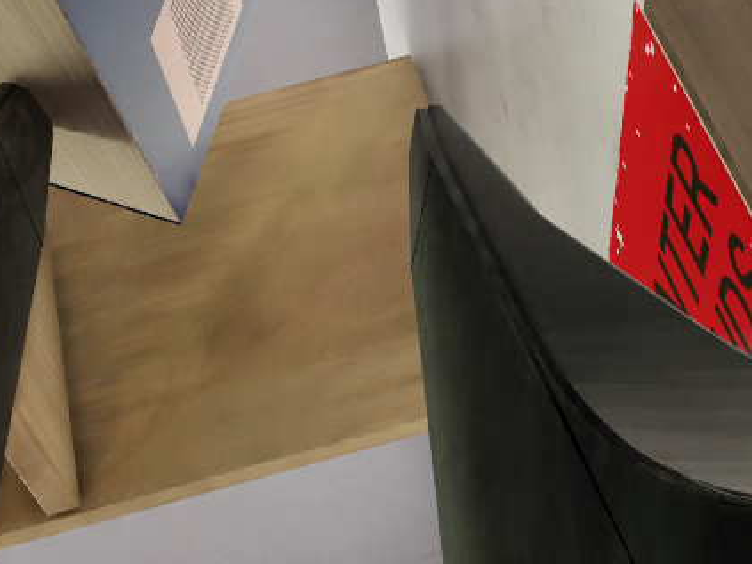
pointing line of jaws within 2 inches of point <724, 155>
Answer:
Nope.
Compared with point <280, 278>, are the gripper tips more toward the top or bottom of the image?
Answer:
Top.
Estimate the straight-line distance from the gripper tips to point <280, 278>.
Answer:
17.5 inches.
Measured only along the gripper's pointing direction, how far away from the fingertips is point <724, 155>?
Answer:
0.9 inches.
